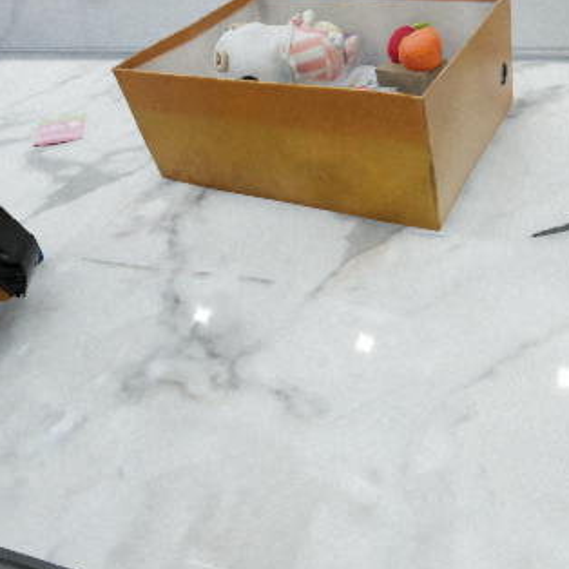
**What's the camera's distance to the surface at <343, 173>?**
About 44.2 cm.

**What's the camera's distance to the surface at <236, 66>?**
About 49.7 cm.

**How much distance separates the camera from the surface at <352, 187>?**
About 44.8 cm.

